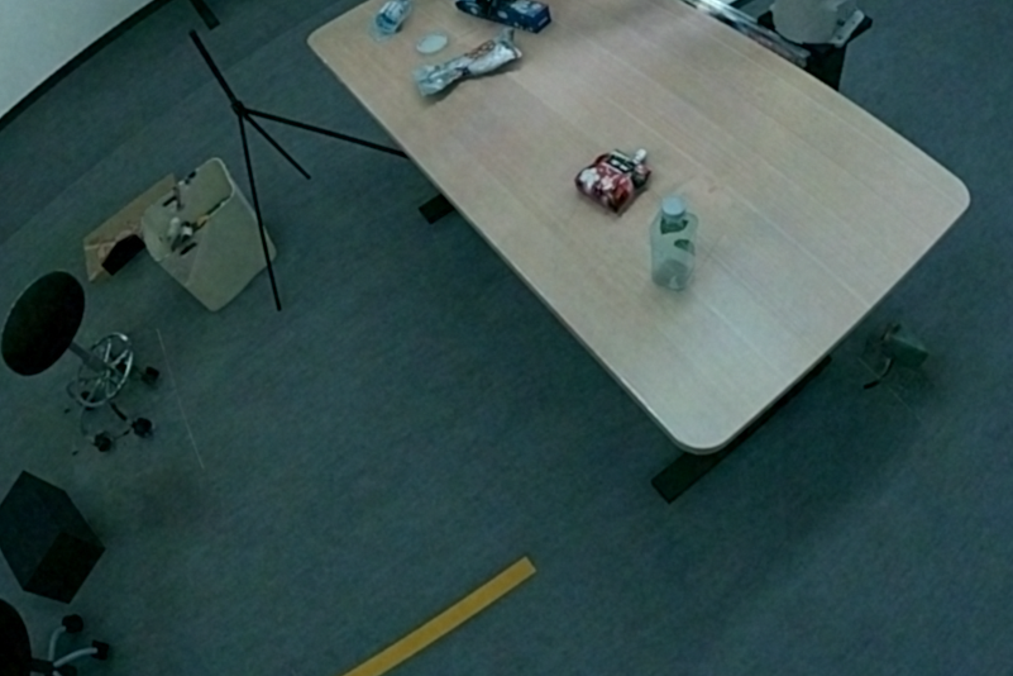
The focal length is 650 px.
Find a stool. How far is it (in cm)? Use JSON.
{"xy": [6, 669], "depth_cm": 104.8}
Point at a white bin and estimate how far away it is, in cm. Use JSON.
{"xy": [200, 265], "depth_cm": 186.0}
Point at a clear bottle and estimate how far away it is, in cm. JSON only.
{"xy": [667, 266], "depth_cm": 86.7}
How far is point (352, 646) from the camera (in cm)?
137.9
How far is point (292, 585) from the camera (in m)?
1.486
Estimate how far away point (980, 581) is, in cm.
114.0
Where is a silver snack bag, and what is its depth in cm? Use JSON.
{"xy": [491, 57], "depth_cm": 122.9}
